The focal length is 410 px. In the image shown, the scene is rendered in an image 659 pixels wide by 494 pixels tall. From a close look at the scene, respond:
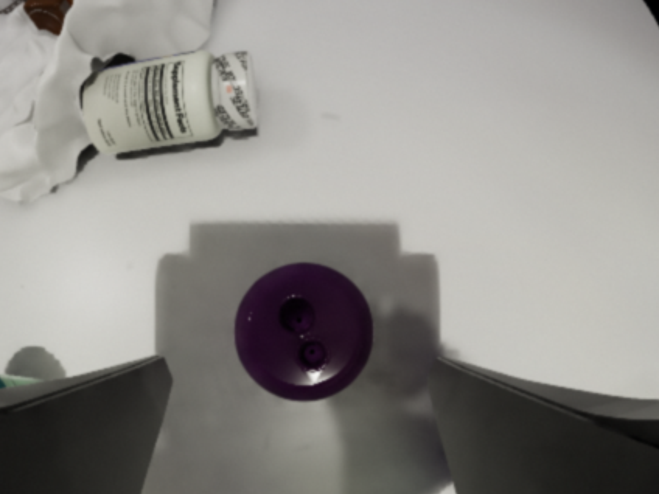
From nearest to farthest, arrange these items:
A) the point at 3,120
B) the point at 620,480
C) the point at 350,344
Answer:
the point at 620,480 < the point at 350,344 < the point at 3,120

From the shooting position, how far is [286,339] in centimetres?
12.3

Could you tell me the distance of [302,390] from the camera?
0.121 metres

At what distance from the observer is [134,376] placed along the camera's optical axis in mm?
82

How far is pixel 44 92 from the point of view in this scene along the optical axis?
0.143 metres

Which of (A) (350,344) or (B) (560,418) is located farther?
(A) (350,344)

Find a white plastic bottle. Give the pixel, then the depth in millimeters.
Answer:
[143,118], 170 millimeters

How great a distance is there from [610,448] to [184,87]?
0.188m

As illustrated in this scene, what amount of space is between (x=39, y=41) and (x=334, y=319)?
0.921 feet

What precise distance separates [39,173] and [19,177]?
15 millimetres

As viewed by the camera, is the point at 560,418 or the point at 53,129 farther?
the point at 53,129

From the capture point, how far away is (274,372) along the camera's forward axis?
0.121 meters

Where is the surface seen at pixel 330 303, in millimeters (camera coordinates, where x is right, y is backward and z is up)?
(0, -126, -18)

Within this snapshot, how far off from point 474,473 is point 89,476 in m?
0.078

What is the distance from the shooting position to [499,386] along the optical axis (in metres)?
0.069

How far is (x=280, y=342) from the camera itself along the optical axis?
123 millimetres

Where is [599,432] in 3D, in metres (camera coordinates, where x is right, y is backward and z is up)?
(0.035, -0.041, -0.024)

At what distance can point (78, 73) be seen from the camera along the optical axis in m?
0.153
